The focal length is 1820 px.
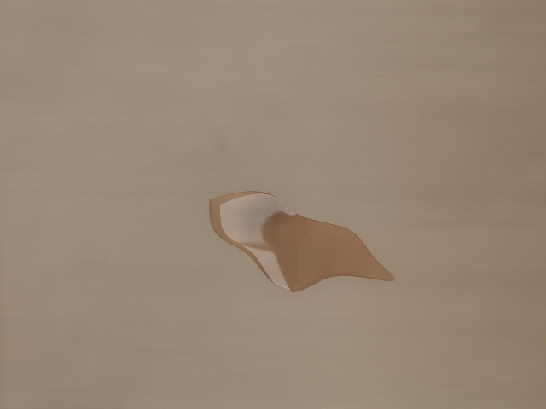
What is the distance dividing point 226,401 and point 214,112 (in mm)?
96

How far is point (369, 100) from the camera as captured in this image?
606 millimetres

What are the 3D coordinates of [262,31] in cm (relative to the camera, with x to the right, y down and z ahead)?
(-0.4, -5.8, 60.9)

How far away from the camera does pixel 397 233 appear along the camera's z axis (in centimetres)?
60.2

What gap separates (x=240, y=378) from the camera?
597mm

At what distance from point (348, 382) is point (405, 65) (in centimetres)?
10.7

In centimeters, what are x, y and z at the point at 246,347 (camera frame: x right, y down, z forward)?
(-0.9, 4.7, 59.8)

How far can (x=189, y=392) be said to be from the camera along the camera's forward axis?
596 millimetres

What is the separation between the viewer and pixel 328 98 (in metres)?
0.606

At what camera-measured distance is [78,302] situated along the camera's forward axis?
23.61 inches

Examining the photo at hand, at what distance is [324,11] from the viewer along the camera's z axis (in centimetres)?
60.9

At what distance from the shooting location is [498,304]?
1.965ft

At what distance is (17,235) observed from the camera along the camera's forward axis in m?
0.602

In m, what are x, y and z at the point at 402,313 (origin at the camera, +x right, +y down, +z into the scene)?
(0.042, 0.036, 0.599)

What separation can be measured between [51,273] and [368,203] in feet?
0.351

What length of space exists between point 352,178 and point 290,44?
5.0 centimetres

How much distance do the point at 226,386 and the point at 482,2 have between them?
0.505 feet

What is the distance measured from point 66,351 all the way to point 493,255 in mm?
144
